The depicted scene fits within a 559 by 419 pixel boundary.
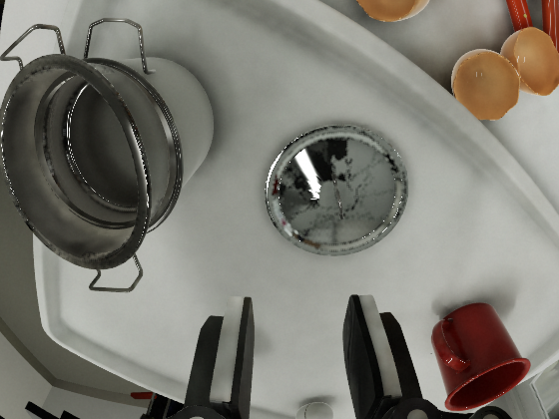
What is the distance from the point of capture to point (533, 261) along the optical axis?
8.97 inches

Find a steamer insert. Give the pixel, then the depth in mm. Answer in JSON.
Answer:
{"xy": [83, 118], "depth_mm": 139}

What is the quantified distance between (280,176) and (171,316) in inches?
7.48

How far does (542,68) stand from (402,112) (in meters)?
0.113

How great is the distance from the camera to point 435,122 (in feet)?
0.551

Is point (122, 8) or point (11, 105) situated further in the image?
point (122, 8)

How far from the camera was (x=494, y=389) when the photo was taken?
0.221 metres

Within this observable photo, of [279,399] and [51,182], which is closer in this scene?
[51,182]

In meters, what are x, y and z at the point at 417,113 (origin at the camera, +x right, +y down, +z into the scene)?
(0.087, -0.061, 0.172)

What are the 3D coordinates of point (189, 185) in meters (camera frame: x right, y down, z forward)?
(-0.064, -0.018, 0.210)

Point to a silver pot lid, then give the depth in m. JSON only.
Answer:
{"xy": [331, 206], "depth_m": 0.208}

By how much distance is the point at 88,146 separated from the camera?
14.7 cm

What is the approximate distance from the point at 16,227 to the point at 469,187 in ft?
6.046

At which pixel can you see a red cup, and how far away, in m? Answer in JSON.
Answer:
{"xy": [464, 343], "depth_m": 0.222}

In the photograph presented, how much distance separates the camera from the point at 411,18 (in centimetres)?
15.0

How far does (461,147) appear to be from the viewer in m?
0.177

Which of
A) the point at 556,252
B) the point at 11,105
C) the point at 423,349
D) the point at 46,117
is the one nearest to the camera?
the point at 11,105

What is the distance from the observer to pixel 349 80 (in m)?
0.170

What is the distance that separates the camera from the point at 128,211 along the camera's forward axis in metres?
0.160

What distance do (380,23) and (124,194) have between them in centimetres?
18.2
